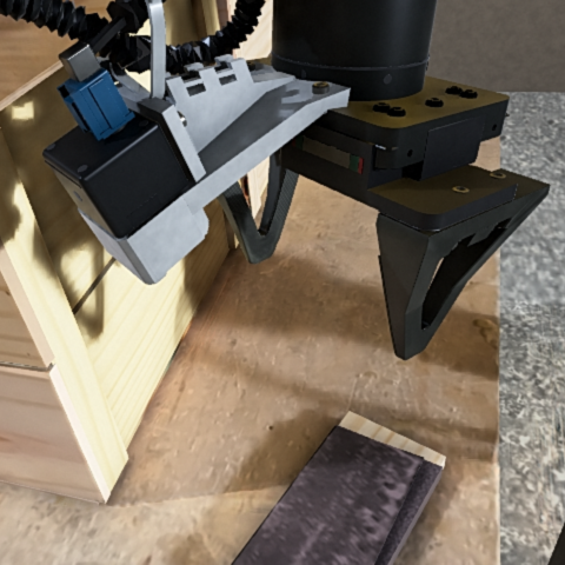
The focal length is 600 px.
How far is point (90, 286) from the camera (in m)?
0.342
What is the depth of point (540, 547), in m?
1.070
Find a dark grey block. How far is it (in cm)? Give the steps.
Pixel: (350, 519)
Edge pixels: (295, 478), (397, 555)
Size in the image = √((397 − 295)² + (555 − 478)²) = 128 px
Physical size ≈ 6.8 cm
Distance = focal length × physical size ÷ size in the image = 600 × 6.8 ÷ 128 = 31.9 cm
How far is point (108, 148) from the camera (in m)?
0.169
